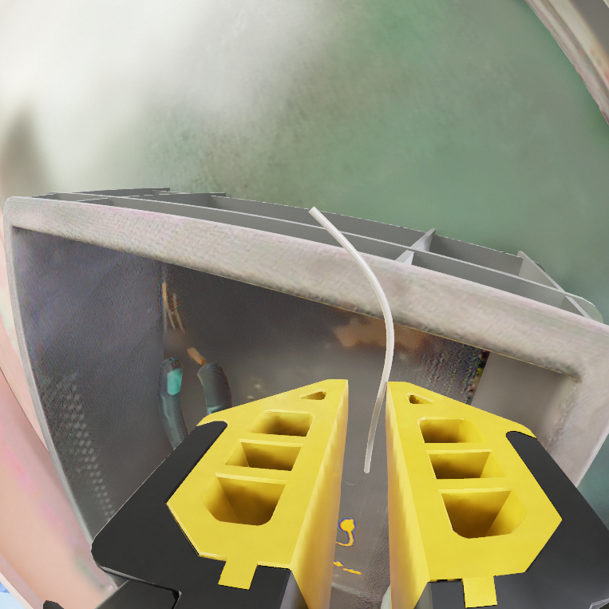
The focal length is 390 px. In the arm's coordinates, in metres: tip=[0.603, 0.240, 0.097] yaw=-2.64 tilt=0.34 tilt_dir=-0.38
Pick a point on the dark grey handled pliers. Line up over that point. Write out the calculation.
Dark grey handled pliers: at (168, 387)
Where the gripper would land: (417, 291)
Error right in the picture ≈ -0.166 m
Error up in the picture ≈ -0.076 m
Picture right, in the arm's axes = (cos(yaw), sin(yaw)) = (cos(-2.64), sin(-2.64)) = (-0.877, -0.481)
Picture up, in the arm's axes = (-sin(yaw), cos(yaw)) = (0.481, -0.877)
Move = error right * picture right + error up * picture up = -0.166 * (-0.877, -0.481) + (-0.076) * (0.481, -0.877) = (0.109, 0.146) m
New position = tip + move = (0.603, 0.240) + (0.109, 0.146) = (0.712, 0.386) m
Distance to move = sqrt(0.109^2 + 0.146^2) = 0.182 m
Lined up before moving (within 0.02 m)? 0.182 >= 0.02, so no
